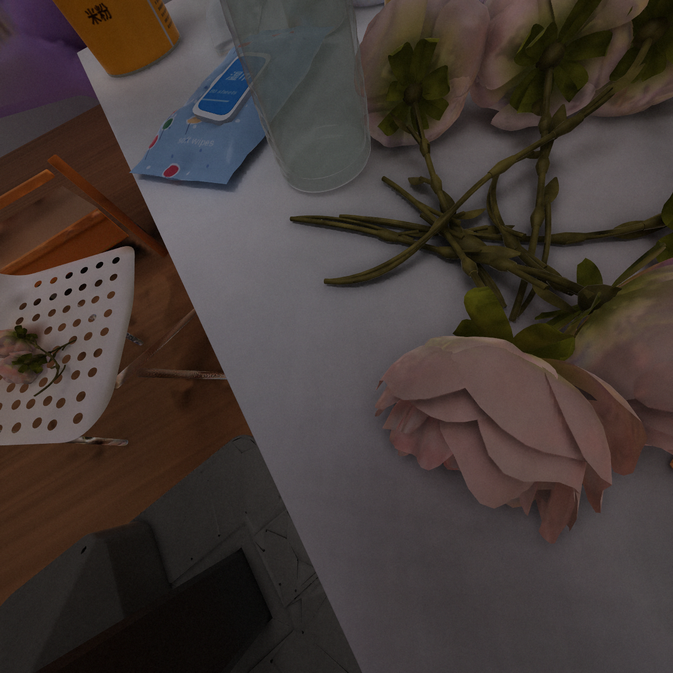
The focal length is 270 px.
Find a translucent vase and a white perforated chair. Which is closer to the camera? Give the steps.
Translucent vase: pixel (326, 143), depth: about 17.1 cm
White perforated chair: pixel (116, 336), depth: about 58.2 cm
Comparison: 17.1 < 58.2
Closer: translucent vase
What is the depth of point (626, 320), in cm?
7.9
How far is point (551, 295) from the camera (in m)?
0.11
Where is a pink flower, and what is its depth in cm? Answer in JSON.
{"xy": [646, 76], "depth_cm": 15.4}
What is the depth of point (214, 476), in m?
0.58
